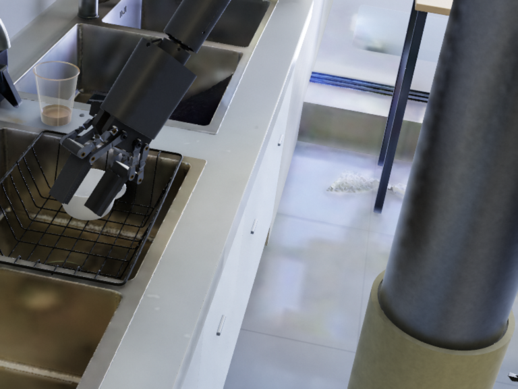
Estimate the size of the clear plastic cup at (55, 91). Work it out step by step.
Actual size ≈ 11.4 cm
Endpoints: (55, 60), (55, 126)
Apparent size = 126 − 60 = 66 px
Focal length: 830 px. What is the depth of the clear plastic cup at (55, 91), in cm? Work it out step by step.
Depth = focal length × actual size ÷ apparent size = 830 × 11.4 ÷ 66 = 143.4 cm
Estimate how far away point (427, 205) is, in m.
0.790
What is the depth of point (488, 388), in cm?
89.3
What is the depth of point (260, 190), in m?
1.901
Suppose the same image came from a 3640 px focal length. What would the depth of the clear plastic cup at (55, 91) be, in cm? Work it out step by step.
Depth = focal length × actual size ÷ apparent size = 3640 × 11.4 ÷ 66 = 628.7 cm
